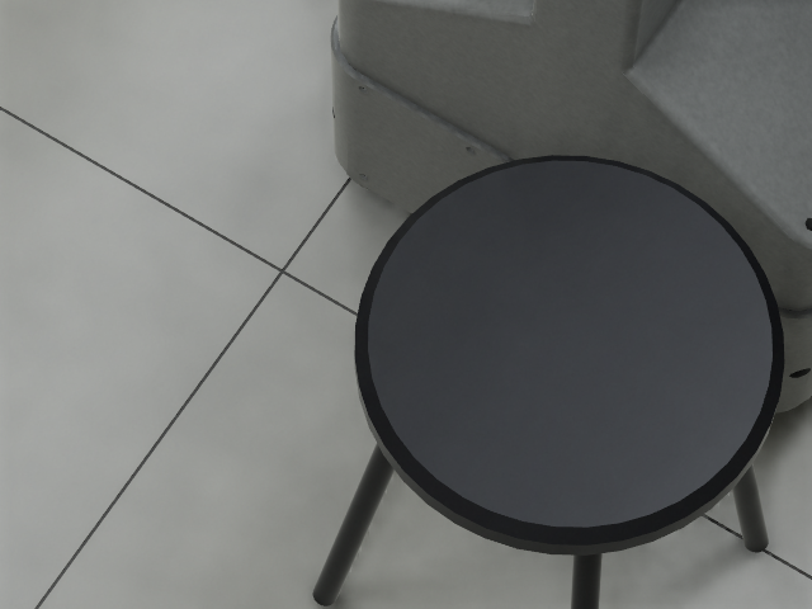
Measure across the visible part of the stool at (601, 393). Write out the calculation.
True size ≈ 31.1 cm
Endpoints: (355, 372), (776, 409)
Size in the image = sqrt((776 - 355)^2 + (409 - 372)^2) = 423 px
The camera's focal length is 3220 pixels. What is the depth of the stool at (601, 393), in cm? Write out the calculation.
Depth = focal length * true size / size in the image = 3220 * 31.1 / 423 = 236.7 cm
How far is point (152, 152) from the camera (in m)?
2.986
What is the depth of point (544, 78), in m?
2.560
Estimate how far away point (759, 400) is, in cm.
236.7
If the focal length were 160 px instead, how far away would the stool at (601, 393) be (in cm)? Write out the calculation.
Depth = focal length * true size / size in the image = 160 * 31.1 / 423 = 11.8 cm
